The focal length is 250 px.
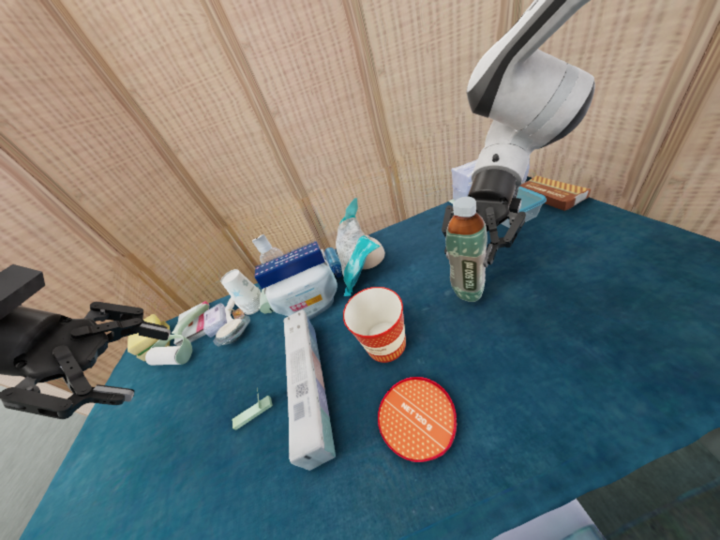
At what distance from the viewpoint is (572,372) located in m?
0.38

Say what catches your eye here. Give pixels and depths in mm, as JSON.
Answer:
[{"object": "dark blue box", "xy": [271, 270], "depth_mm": 548}, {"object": "lint roller", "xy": [162, 352], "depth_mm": 630}, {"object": "red instant noodle bucket", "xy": [387, 334], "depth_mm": 405}, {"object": "tea bottle", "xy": [462, 269], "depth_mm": 434}, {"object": "long box", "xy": [303, 452], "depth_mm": 339}, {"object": "clear plastic bag", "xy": [350, 241], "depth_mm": 632}]

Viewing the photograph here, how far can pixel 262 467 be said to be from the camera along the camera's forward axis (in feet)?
1.33

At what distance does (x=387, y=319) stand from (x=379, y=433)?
0.681 feet

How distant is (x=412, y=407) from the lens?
15.66 inches

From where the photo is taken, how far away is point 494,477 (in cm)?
31.9

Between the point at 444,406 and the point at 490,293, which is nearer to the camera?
the point at 444,406

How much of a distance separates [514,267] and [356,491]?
522mm

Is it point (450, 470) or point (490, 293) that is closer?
point (450, 470)

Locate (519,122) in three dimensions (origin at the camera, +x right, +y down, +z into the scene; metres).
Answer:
(0.258, -0.238, 0.396)

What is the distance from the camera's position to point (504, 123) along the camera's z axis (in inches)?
16.38

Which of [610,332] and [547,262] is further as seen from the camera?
[547,262]

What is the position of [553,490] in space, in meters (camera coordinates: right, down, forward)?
(0.234, 0.267, 0.297)

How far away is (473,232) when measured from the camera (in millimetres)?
371

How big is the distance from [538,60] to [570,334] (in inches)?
16.81

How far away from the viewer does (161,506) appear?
40.7cm

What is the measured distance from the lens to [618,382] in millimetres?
354

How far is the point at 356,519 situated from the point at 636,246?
71.5 cm
